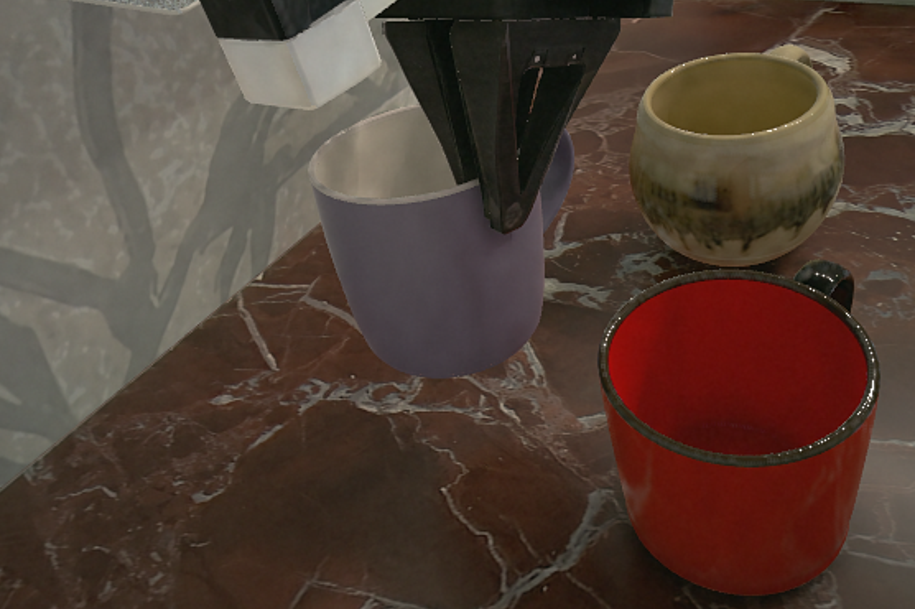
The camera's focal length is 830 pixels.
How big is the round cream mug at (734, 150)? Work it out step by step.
Real size ≈ 11.4 cm
Edge pixels: (720, 54), (751, 264)
Size in pixels = √((751 − 720)² + (264 − 54)²) = 212 px
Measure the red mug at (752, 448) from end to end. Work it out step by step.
Real size ≈ 11.7 cm
Edge pixels: (720, 270), (779, 592)
Size in pixels = √((779 − 720)² + (592 − 270)²) = 327 px
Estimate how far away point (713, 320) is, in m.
0.330
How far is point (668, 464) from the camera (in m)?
0.269
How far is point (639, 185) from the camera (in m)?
0.430
